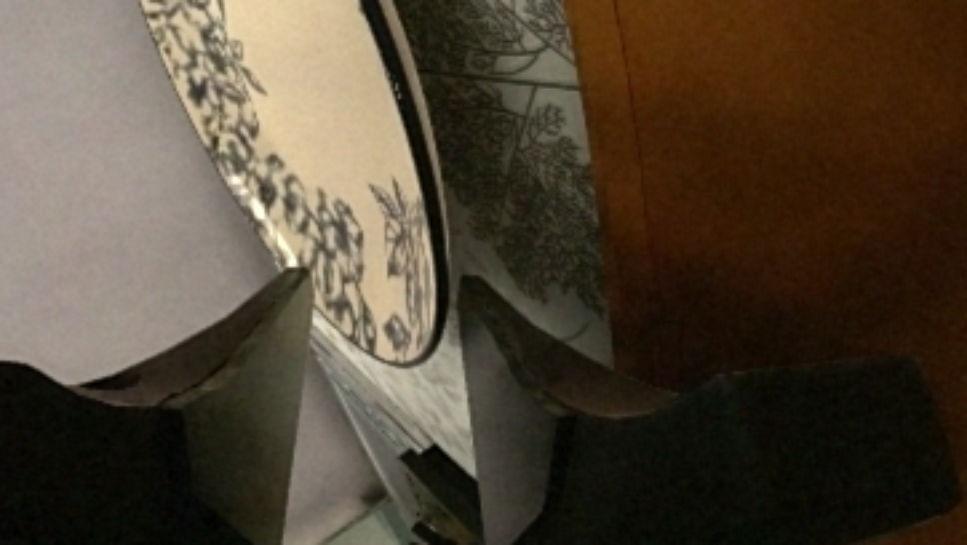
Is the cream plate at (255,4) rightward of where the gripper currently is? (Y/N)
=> N
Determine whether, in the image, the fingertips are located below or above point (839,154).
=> below
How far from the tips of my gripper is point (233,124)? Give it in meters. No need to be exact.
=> 0.15 m
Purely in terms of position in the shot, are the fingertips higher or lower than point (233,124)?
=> lower
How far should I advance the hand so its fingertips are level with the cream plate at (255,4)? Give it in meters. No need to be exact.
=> 0.09 m
